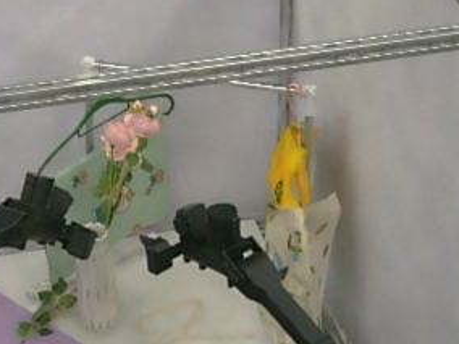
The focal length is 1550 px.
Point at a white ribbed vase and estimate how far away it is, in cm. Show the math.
Location: (97, 317)
Edges: (89, 222), (101, 332)
Span in the image = √((101 - 89)² + (332 - 222)²) = 111 px
Physical span ≈ 24.7 cm
Distance from the camera = focal length · physical span / span in the image = 1550 · 24.7 / 111 = 344.9 cm
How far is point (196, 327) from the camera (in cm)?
331.4
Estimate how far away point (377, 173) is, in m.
2.978
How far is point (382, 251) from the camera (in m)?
3.018
